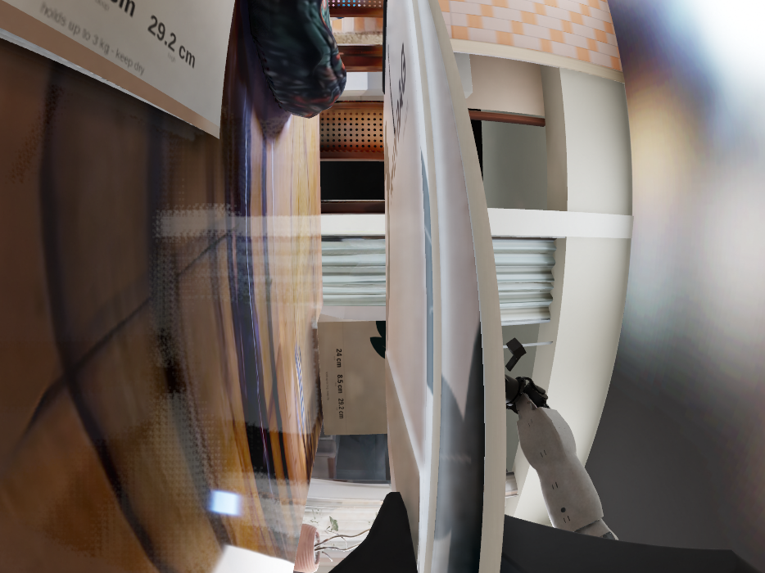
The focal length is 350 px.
Relative to the jaws, the side-to-side position of the dark floral pouch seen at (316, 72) is 6cm left.
Relative to the jaws, the side-to-side position of pixel (199, 96) is 10cm left.
Relative to the jaws, the side-to-side position of pixel (134, 62) is 10cm left.
Relative to the jaws, the side-to-side position of pixel (212, 43) is 10cm left.
Going by the hand-eye camera, the hand must shift toward the dark floral pouch up.
Along the gripper's pointing direction, the dark floral pouch lies ahead of the fingertips by 22cm.
